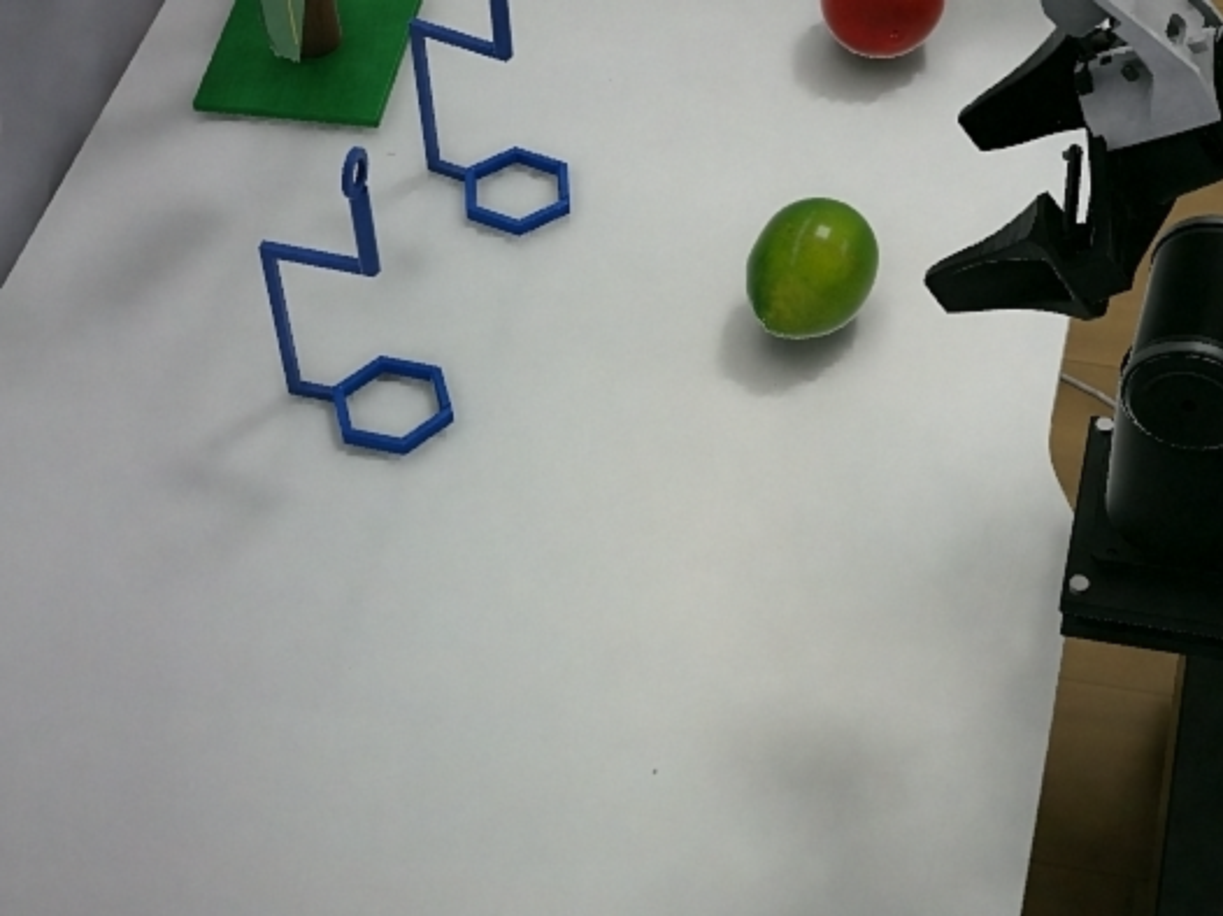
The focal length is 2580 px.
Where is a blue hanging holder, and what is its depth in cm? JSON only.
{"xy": [545, 217], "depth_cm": 144.4}
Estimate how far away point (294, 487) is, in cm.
131.6
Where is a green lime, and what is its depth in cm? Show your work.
Position in the image: (803, 294)
Endpoints: (812, 198), (812, 337)
Span in pixels = 337 - 198 = 139 px
Actual span ~ 7.5 cm
Depth = focal length * actual span / span in pixels = 2580 * 7.5 / 139 = 139.2 cm
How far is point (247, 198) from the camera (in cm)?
145.4
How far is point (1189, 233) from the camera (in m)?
1.160
